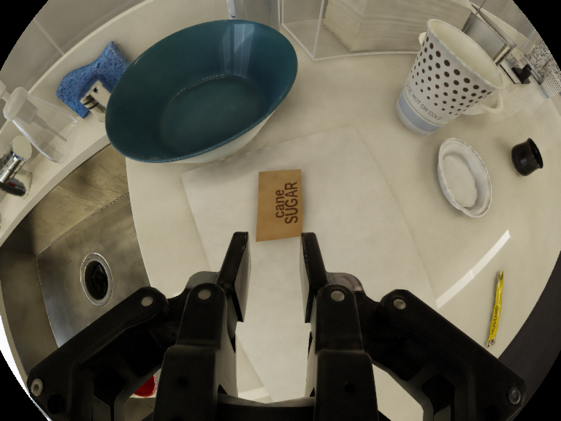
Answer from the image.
Query: What is the forward (approach-axis) distance from the jaw tips to the sugar packet at [275, 204] (mm)? Digits only.
Result: 76
Query: How far do I need to slide sideways to line up with pixel [286, 145] (mm)? Digits only. Count right as positive.
Result: 9
Query: How far should the end effector advance along its axis to be level with the clear soap pump bottle at [54, 120] (mm)? Digits only.
Result: 104
Query: Identify whether the shallow round white dish at [473, 181] is left or right of the gripper in the image.
Result: right
